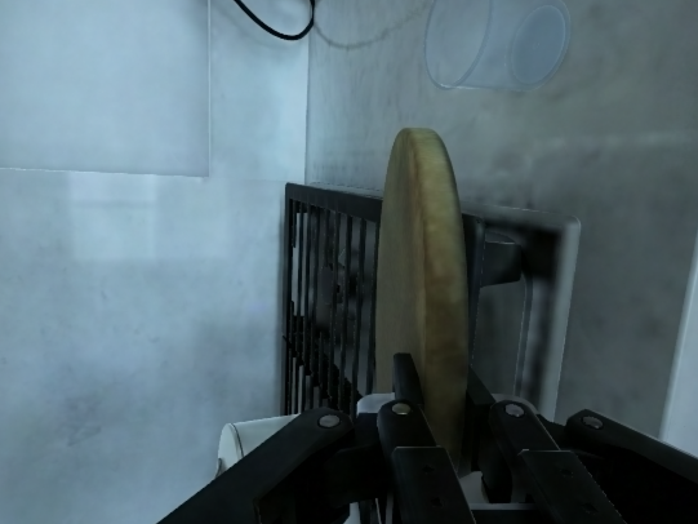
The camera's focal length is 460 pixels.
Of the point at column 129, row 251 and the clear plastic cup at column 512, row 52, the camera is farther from the point at column 129, row 251.
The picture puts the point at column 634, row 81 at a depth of 23.6 centimetres.
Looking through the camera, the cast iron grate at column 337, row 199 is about 50.9 centimetres away.
